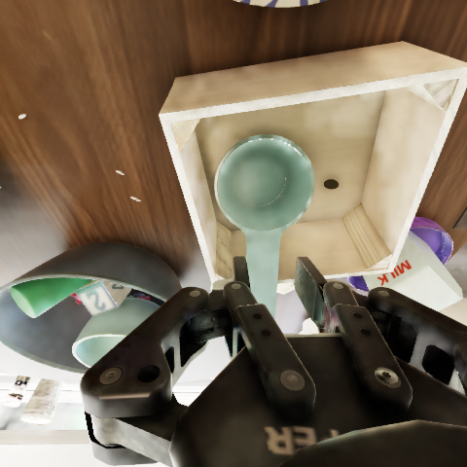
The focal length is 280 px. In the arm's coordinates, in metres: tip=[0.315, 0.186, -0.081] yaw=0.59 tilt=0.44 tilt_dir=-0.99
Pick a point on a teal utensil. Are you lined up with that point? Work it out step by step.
Teal utensil: pixel (276, 173)
Going straight down, the gripper lands at: (266, 248)
Gap right in the picture ≈ 0.009 m
Gap up in the picture ≈ 0.031 m
Picture right, in the arm's axes = (cos(yaw), sin(yaw)) = (cos(0.59), sin(0.59)) = (0.831, 0.556)
Picture up, in the arm's axes = (-sin(yaw), cos(yaw)) = (-0.556, 0.831)
Move = gap right * picture right + gap up * picture up = 0.009 * (0.831, 0.556) + 0.031 * (-0.556, 0.831) = (-0.010, 0.031) m
New position = tip + move = (0.315, 0.186) + (-0.010, 0.031) = (0.305, 0.217) m
Distance to move = sqrt((-0.010)^2 + 0.031^2) = 0.033 m
Lined up (within 0.02 m)? 0.033 >= 0.02, so no
